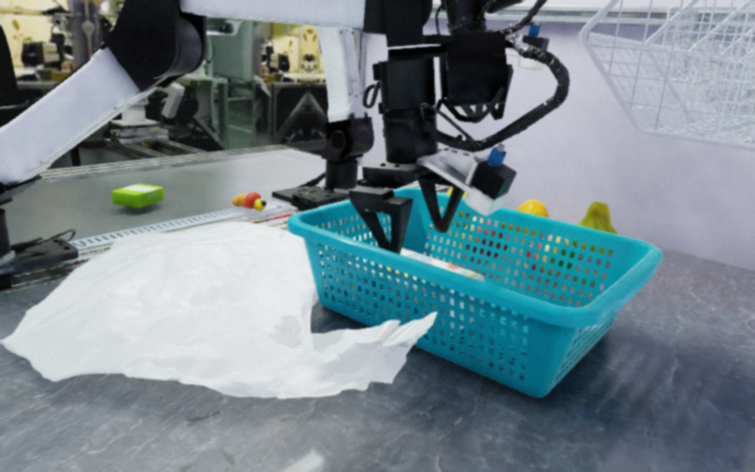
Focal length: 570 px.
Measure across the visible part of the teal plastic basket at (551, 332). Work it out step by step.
Real span ~ 33.0 cm
Opposite edges: (305, 251), (611, 324)
Span in pixels = sqrt((611 - 305)**2 + (324 - 251)**2) = 315 px
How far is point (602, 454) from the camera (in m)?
0.457
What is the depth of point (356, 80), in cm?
105.1
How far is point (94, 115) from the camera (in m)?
0.599
